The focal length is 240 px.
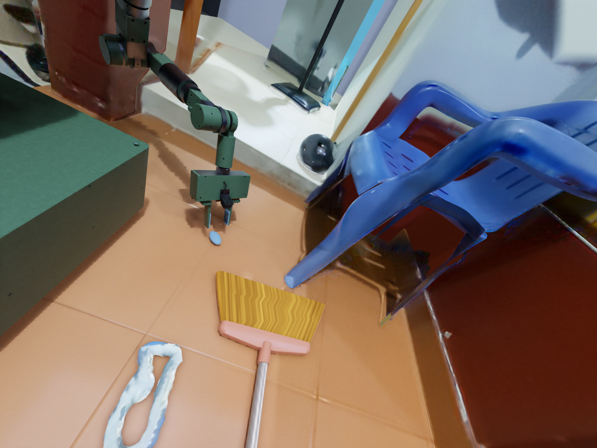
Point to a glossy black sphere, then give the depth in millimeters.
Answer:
[322, 150], 1068 millimeters

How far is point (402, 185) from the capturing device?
0.499 m

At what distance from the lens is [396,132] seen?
80.9 cm

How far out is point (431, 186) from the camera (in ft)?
1.567

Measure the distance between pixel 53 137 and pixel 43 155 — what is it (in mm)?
56

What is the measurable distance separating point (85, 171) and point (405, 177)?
602 mm

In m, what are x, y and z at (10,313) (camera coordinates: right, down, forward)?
(-0.446, 0.139, 0.364)

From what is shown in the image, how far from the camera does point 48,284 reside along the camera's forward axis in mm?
416

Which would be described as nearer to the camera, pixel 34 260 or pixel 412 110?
pixel 34 260

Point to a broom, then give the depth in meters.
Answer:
(245,306), 0.598 meters

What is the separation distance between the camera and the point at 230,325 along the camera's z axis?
55.3 centimetres

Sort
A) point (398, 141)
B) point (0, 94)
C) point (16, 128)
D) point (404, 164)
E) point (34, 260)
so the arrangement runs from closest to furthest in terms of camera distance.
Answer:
point (34, 260)
point (16, 128)
point (0, 94)
point (404, 164)
point (398, 141)

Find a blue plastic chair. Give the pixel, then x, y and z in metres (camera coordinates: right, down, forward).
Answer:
(523, 139), at (0.366, -0.138, 0.383)

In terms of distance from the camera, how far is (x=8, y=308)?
0.354 metres

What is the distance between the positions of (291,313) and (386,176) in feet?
1.414

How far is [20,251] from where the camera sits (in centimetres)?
33.0

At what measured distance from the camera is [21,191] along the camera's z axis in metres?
0.340

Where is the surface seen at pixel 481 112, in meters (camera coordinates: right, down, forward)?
(0.616, -0.376, 0.791)

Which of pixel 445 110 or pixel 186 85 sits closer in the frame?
pixel 186 85

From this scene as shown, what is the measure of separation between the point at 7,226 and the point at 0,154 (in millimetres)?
149
